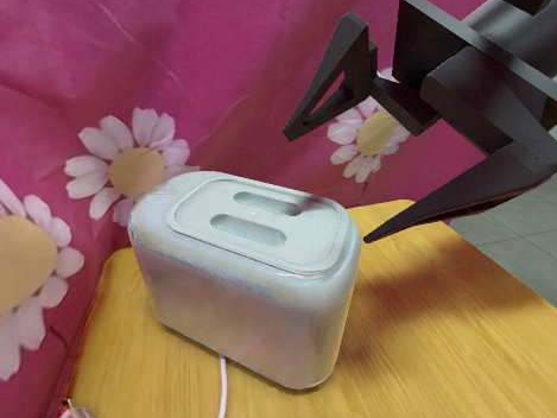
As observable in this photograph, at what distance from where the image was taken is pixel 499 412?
0.260 metres

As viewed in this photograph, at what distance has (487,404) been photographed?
265 millimetres

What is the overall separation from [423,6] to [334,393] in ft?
1.063

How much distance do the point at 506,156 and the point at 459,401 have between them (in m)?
0.277

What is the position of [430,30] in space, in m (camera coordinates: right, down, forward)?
(0.082, -0.098, 0.142)

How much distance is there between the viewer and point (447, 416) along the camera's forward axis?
25.4 centimetres

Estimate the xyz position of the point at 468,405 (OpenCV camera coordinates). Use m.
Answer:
(0.187, 0.197, 0.262)

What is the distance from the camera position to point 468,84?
125 millimetres

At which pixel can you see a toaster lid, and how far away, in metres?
(282, 226), 0.218 metres

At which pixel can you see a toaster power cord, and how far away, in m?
(221,413), 0.235 m

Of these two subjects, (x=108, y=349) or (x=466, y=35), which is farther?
(x=108, y=349)

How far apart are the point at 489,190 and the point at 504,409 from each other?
283 millimetres

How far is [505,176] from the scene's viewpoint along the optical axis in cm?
11.4

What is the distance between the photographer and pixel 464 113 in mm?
128

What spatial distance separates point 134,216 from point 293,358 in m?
0.188

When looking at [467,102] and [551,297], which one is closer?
[467,102]

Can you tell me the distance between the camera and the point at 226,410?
24.3 centimetres

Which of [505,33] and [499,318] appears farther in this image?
[499,318]

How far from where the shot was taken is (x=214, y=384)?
0.851 feet
